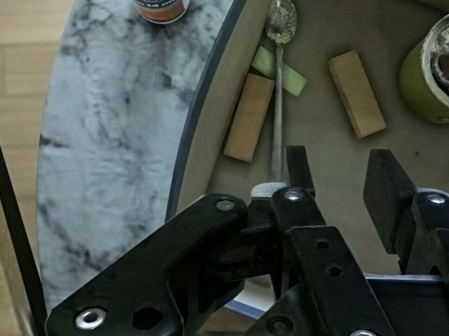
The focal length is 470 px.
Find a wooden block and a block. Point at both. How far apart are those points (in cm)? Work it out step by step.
Wooden block: at (239, 133), depth ≈ 41.4 cm
Block: at (356, 82), depth ≈ 42.0 cm
Gap across the image ≈ 11.5 cm
Depth gap = 42.0 - 41.4 = 0.6 cm
Total distance = √(gap across the image² + depth gap²) = √(11.5² + 0.6²) = 11.5 cm
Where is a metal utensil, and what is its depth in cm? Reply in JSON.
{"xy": [278, 31], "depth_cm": 43.2}
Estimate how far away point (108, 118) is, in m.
0.43
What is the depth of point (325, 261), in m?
0.09
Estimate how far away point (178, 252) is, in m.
0.10
